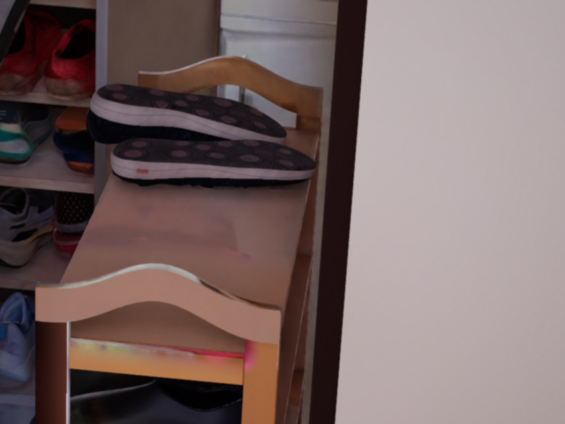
Checking: how far is the spot at (9, 1) from my camera right now? Report lengths in feet.
8.3 ft
Checking: how far is the upturned shoe at (260, 159) from my camera right now? Report lengths in feet.
7.4 ft
Checking: how far is the spot at (456, 95) from my camera right now? Report lengths in feet.
4.9 ft
Checking: how far is the spot at (239, 179) from my camera right now? Report lengths in feet.
7.4 ft
